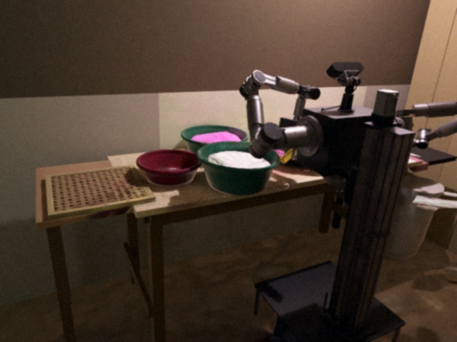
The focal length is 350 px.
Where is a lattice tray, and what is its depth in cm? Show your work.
Pixel: (60, 212)
Edge pixels: (46, 197), (144, 181)
Size in pixels = √((144 − 46)² + (197 − 181)²) = 99 px
True size ≈ 39.9 cm
Depth = focal length × true size ÷ size in pixels = 350 × 39.9 ÷ 99 = 141.1 cm
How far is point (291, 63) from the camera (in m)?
2.28
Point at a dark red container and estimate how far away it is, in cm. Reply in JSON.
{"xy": [174, 160], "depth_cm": 180.8}
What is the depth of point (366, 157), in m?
1.25
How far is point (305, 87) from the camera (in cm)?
155.6
